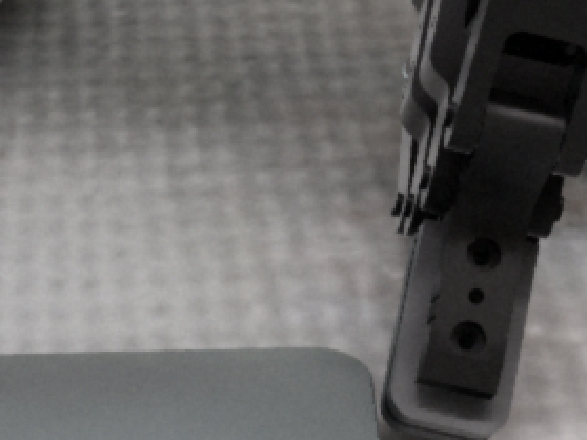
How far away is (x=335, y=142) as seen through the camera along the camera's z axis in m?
0.46

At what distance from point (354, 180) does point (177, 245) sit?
4.9 centimetres

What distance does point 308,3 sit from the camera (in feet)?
1.72

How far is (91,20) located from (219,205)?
4.14 inches

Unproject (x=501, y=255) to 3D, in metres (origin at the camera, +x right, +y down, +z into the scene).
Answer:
(0.038, 0.006, 0.341)

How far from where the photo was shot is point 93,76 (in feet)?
1.59

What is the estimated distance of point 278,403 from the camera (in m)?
0.34

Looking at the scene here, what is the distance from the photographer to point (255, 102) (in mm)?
474

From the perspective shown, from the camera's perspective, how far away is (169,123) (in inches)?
18.31

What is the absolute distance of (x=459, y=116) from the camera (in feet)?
1.08

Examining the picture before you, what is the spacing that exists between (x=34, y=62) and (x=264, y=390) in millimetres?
175

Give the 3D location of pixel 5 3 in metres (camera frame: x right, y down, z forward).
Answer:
(-0.080, -0.060, 0.524)

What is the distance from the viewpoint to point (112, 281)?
405 millimetres

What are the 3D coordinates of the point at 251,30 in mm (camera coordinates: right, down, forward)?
(-11, -51, 509)

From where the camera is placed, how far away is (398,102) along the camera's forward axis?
18.66 inches
